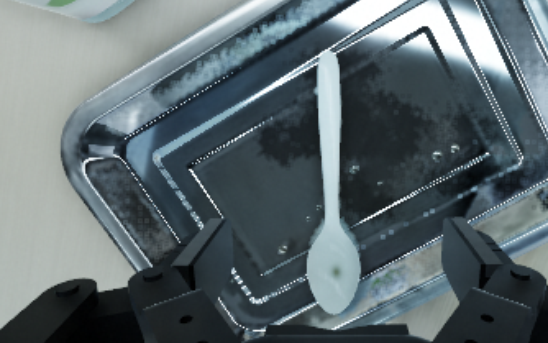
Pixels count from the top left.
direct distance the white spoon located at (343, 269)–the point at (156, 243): 11.0cm.
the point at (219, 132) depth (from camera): 21.8cm.
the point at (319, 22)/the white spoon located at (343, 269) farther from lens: The white spoon located at (343, 269).
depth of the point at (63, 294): 10.3cm.
